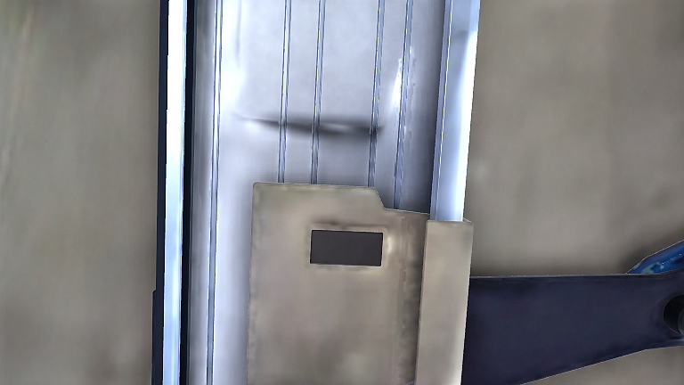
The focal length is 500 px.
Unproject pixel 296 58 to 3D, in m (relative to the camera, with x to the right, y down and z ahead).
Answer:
(-0.009, -0.027, 0.102)

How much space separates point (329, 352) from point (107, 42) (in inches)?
3.37

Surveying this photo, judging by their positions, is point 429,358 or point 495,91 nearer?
point 429,358

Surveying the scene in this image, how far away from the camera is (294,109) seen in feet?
0.337

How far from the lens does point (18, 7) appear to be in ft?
0.370

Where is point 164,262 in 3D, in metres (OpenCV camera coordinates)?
(-0.034, 0.013, 0.095)

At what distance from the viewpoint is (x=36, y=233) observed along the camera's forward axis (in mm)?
114

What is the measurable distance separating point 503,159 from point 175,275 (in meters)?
0.085

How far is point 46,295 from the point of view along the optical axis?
0.376 ft

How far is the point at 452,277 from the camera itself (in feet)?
0.319

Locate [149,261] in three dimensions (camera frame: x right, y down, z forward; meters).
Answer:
(-0.045, 0.016, 0.118)

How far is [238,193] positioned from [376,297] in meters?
0.035

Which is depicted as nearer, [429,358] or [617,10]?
[429,358]

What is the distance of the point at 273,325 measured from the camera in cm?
10.2

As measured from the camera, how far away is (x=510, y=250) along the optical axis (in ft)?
0.428

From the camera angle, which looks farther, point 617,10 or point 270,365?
point 617,10

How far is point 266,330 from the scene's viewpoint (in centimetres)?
10.2

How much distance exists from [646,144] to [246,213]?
10.8cm

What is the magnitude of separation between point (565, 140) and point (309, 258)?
0.077 metres

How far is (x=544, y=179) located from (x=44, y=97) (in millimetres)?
123

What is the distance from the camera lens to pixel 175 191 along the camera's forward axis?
0.094m
